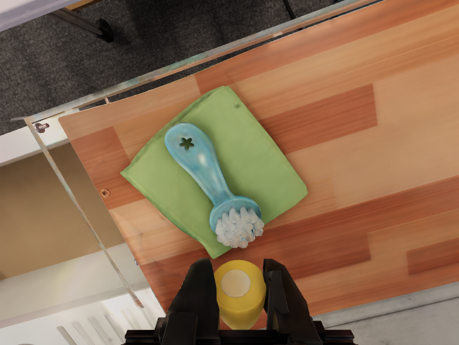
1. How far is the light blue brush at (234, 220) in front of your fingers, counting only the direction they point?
26 mm
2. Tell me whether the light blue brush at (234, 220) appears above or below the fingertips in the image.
Above
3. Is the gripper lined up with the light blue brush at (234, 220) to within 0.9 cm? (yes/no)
No
